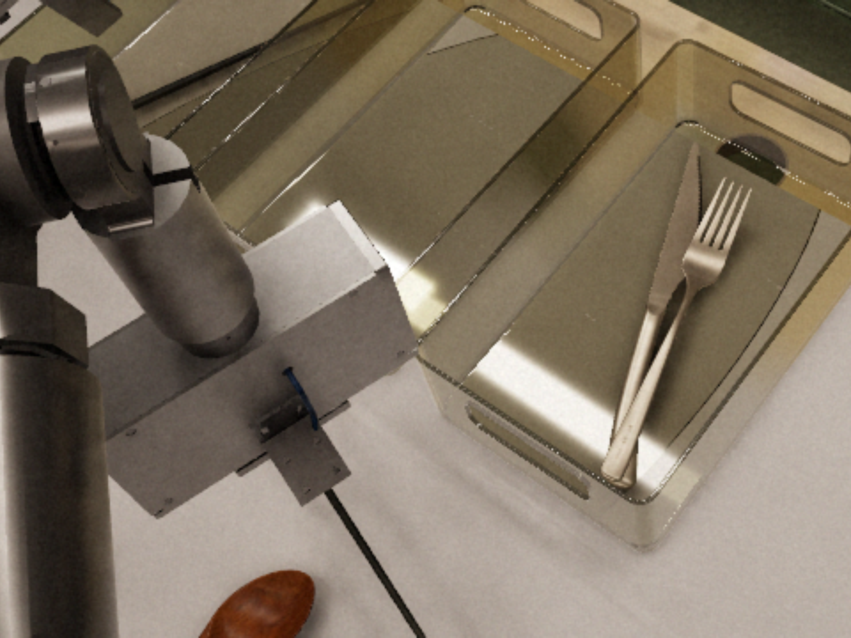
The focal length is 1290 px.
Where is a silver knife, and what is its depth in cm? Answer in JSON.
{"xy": [640, 362], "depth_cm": 73.6}
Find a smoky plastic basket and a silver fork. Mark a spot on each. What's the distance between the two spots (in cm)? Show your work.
Smoky plastic basket: at (491, 362), depth ≈ 75.7 cm
Silver fork: at (695, 259), depth ≈ 76.9 cm
Offset in the image plane ≈ 13.6 cm
Depth offset = 76.9 - 75.7 = 1.2 cm
Straight-line distance = sqrt(offset in the image plane^2 + depth offset^2) = sqrt(13.6^2 + 1.2^2) = 13.7 cm
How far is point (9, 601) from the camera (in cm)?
33.4
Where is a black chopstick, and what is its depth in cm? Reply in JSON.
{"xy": [408, 614], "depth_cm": 64.1}
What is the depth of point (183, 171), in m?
0.451
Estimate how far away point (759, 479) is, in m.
0.703
